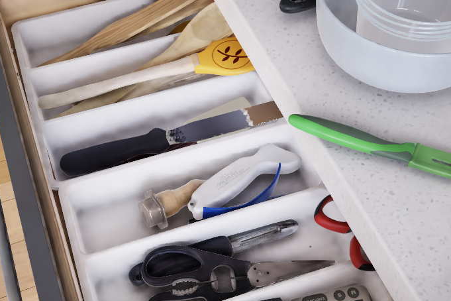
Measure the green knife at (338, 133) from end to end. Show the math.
Actual size ≈ 11.1 cm
Endpoints: (288, 119), (413, 154)
Apparent size = √((413 - 288)² + (154 - 119)²) = 130 px
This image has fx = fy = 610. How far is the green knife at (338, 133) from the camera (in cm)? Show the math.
Depth = focal length × actual size / apparent size = 610 × 11.1 / 130 = 52.1 cm
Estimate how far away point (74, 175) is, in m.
0.719
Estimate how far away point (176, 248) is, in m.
0.629
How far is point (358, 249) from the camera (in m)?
0.585
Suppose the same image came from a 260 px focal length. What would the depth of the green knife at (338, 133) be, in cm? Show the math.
Depth = focal length × actual size / apparent size = 260 × 11.1 / 130 = 22.2 cm
